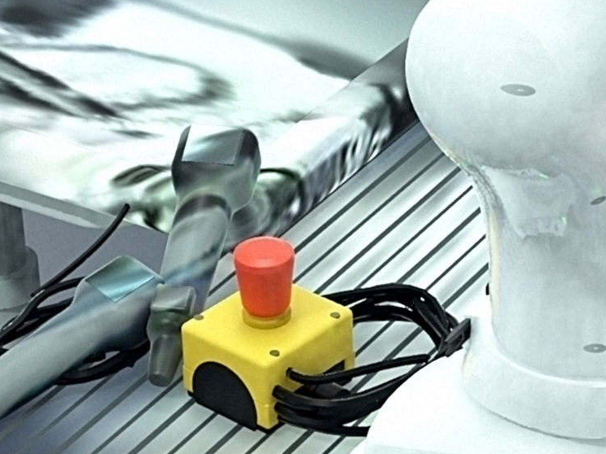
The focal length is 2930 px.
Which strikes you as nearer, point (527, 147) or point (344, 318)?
point (527, 147)

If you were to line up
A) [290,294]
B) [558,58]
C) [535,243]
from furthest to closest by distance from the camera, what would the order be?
[290,294], [535,243], [558,58]

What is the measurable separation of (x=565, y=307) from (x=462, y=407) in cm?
11.1

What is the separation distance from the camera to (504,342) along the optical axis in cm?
155.0

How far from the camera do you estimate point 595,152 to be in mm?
1407

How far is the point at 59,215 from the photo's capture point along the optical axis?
203.9cm

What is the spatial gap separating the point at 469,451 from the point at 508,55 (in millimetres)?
292

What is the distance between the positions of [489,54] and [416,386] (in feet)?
1.04

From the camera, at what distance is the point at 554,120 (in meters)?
1.38

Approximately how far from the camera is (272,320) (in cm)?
175.7

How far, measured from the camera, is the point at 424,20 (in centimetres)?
139.8

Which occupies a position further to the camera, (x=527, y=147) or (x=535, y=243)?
(x=535, y=243)

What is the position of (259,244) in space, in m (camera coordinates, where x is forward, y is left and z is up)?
(1.750, 0.026, -0.010)

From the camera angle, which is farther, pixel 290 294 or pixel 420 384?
pixel 290 294

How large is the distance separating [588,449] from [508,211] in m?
0.16

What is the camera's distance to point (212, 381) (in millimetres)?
1765

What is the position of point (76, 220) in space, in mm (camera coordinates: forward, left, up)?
(2032, 157, 4)

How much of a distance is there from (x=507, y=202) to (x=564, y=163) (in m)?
0.06

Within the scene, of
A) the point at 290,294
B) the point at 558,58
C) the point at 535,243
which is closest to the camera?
the point at 558,58

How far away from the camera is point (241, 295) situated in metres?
1.75

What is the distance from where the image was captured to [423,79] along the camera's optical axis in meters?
1.40

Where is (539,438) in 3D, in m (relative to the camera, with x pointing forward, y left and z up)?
(1.553, -0.125, -0.112)

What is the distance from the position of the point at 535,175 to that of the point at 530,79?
2.34 inches
